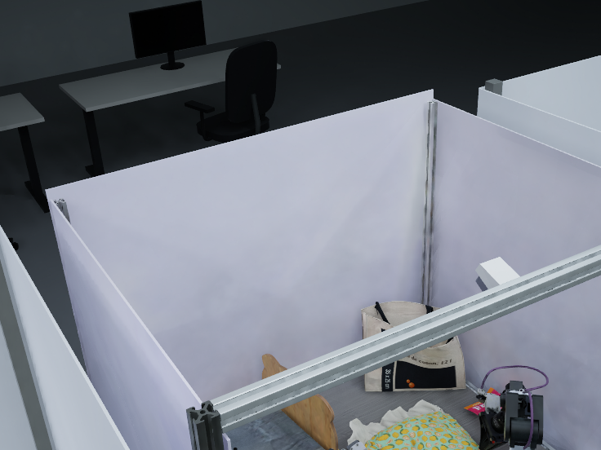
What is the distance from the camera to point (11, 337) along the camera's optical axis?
2.07 metres

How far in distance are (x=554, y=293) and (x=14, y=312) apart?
134.6 cm

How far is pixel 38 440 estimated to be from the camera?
2239 mm

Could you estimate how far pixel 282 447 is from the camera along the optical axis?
2.41 metres

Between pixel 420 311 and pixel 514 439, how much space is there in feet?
2.63

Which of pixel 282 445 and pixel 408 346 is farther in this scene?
pixel 282 445

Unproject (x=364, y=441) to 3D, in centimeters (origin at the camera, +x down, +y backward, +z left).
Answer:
(66.2, -240.5, -19.6)

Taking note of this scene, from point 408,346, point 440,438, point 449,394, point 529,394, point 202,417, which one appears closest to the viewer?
point 202,417

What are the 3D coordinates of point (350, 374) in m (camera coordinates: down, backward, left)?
(0.246, -1.296, -0.082)

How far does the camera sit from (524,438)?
1.98 metres

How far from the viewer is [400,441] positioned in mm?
2408

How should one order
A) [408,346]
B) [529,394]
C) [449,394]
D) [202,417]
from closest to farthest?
[202,417] < [408,346] < [529,394] < [449,394]

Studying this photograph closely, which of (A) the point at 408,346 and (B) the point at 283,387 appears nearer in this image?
(B) the point at 283,387

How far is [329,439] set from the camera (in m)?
2.35

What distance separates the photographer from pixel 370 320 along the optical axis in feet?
8.88

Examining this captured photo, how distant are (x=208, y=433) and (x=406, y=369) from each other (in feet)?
5.18

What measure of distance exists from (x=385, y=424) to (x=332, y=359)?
1.33 metres

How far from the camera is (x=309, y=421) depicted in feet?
7.95

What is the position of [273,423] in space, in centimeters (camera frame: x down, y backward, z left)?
(63.2, -249.6, 8.4)

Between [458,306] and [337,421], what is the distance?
130.5 centimetres

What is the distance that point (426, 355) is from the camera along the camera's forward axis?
260.4 centimetres

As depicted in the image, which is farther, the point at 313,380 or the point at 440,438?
the point at 440,438

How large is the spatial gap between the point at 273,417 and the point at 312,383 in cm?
131.5
